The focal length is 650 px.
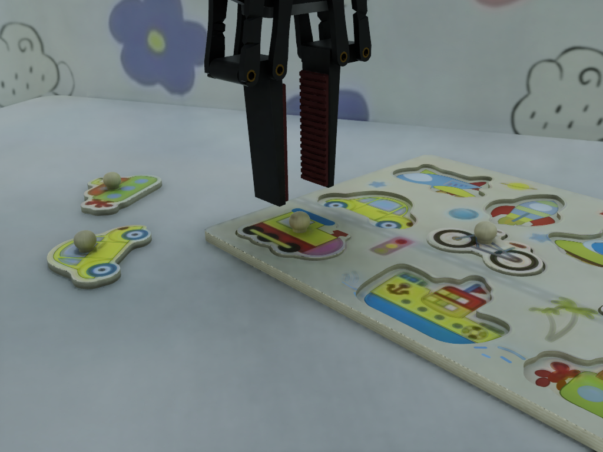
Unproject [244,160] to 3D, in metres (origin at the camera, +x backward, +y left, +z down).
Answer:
(-0.557, 0.049, -0.057)

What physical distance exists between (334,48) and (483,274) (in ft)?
0.492

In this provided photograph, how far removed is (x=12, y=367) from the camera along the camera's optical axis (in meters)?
0.287

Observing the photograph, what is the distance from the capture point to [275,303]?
335 mm

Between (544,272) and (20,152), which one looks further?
(20,152)

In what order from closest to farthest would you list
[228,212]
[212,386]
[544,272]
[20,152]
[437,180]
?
1. [212,386]
2. [544,272]
3. [228,212]
4. [437,180]
5. [20,152]

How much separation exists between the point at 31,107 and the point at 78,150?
207 millimetres

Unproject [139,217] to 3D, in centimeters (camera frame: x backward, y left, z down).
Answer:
(-44.3, 11.1, -0.6)

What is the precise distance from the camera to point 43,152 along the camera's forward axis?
587 mm

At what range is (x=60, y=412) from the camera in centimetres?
25.9

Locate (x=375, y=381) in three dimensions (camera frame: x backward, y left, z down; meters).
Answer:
(-0.274, -0.032, 0.066)

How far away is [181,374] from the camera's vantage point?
28.0cm

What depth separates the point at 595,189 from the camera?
481 millimetres

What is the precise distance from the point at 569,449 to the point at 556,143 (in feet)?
1.351

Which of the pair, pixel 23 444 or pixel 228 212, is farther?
pixel 228 212

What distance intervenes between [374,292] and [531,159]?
278 millimetres

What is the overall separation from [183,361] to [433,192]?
24.1cm

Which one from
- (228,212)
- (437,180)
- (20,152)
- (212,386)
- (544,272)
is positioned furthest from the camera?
(20,152)

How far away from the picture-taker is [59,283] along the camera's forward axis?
14.09 inches

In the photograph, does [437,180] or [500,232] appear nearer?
[500,232]

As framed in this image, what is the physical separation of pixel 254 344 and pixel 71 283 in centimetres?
12.2

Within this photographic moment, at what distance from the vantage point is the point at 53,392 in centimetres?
27.0

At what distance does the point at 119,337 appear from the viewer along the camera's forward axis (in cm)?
30.7
